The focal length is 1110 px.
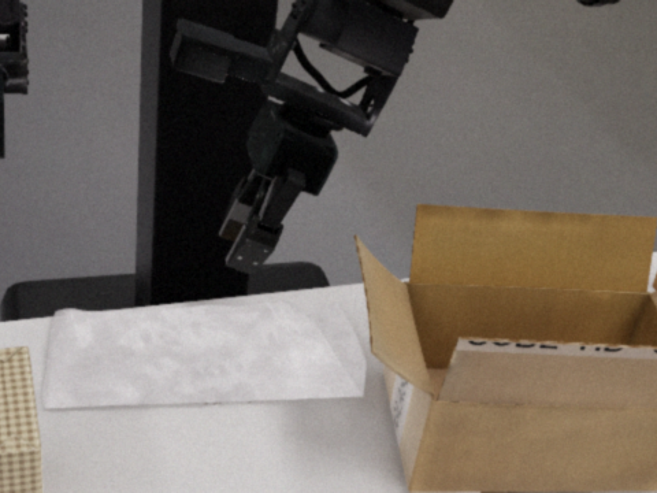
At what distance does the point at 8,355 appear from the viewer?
2.584 feet

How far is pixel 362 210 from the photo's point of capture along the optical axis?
2594 millimetres

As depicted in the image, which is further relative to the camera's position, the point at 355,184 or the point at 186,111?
the point at 355,184

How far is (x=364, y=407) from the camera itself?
0.94 m

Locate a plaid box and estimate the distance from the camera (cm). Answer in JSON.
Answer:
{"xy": [10, 448], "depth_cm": 72.1}

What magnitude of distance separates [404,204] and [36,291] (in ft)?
3.38

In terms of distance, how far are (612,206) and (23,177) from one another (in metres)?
1.42

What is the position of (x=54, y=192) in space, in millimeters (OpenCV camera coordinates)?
(-616, -121, 2503)

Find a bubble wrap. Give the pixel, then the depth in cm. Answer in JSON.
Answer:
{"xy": [212, 366], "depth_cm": 94.3}

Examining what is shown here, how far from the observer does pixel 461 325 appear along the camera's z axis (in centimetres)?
95.2

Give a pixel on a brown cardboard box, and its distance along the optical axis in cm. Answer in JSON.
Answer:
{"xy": [608, 359], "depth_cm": 78.2}

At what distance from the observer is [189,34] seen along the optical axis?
0.85m

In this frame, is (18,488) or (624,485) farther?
(624,485)

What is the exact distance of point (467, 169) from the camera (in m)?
2.80

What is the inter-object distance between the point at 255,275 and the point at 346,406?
1.06 meters

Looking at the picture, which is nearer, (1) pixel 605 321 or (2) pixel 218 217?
(1) pixel 605 321

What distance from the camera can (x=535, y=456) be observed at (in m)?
0.85

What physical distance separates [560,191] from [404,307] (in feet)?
6.47

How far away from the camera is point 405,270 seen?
95.43 inches

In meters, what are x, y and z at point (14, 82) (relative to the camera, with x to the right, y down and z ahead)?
(-0.272, -0.142, 0.967)
